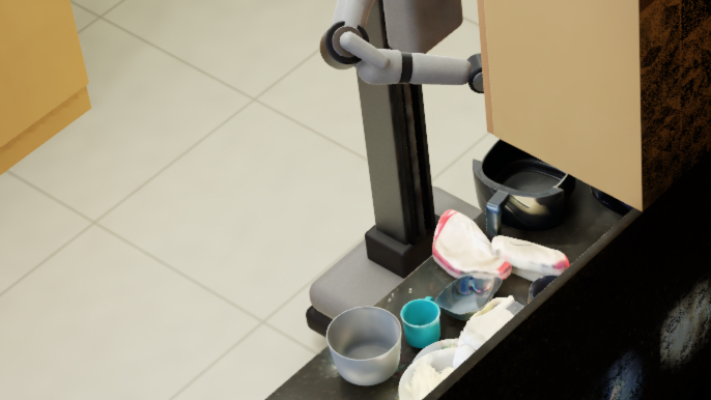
(1) Please check if the grey pot @ 367,346's width goes beyond 1.1 feet.
Solution: No.
(2) How much distance lies between the grey pot @ 367,346 and the white oven mitt @ 452,233, point to point? Round it. Tell me briefly.
Solution: Roughly 1 foot.
